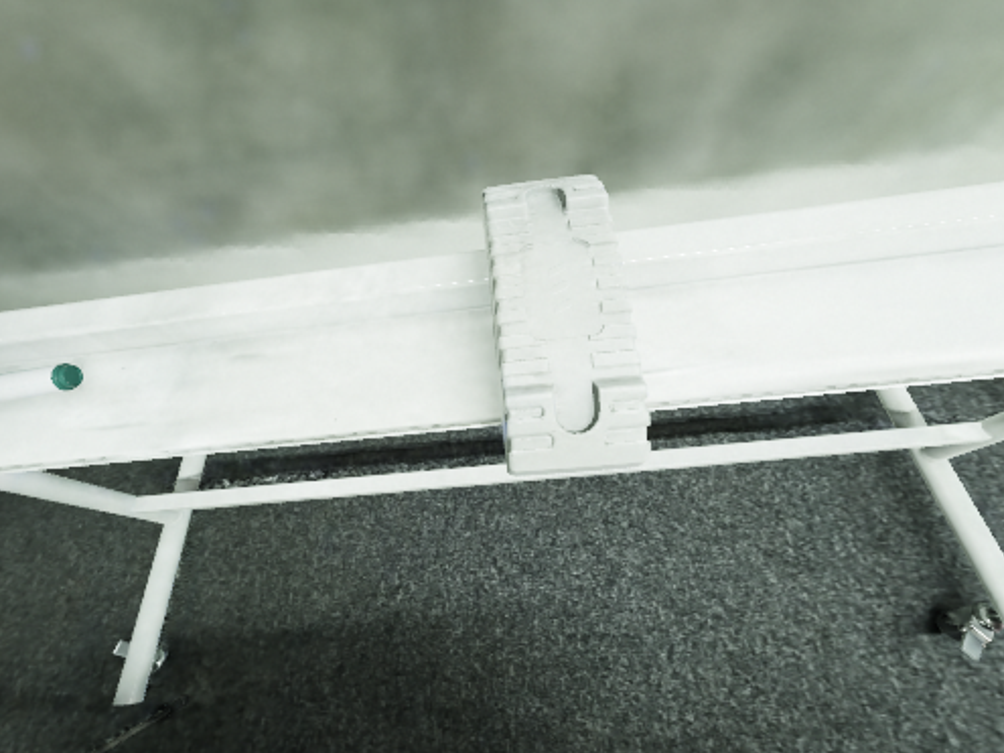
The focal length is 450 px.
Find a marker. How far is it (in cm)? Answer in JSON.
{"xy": [72, 374], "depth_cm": 27.2}
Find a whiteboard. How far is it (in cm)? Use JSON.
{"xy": [964, 268], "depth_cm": 24.0}
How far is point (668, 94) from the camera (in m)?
0.470
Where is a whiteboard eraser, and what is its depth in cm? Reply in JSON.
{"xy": [589, 356], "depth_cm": 17.0}
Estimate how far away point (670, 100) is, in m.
0.476
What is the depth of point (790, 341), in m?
0.232
